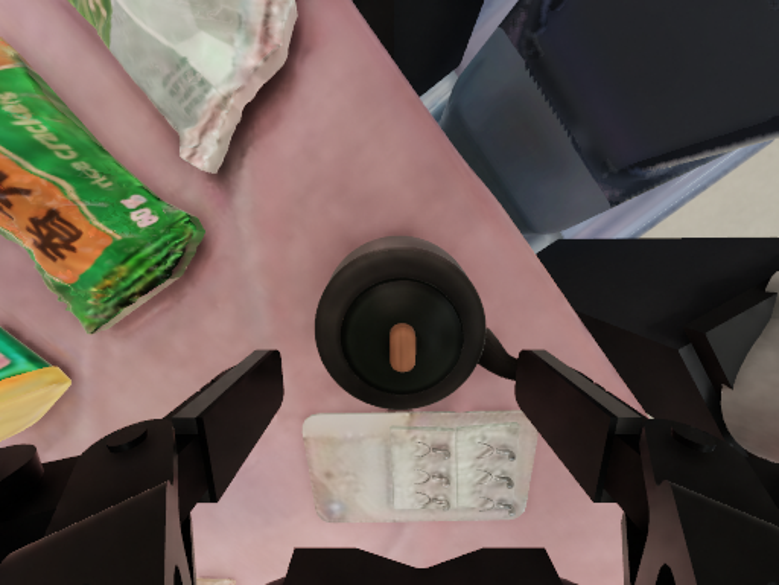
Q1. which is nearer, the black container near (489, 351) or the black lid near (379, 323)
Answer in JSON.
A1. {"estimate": "black lid"}

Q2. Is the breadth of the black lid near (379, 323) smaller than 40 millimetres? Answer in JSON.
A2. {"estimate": false}

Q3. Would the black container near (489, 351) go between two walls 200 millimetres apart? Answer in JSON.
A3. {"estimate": true}

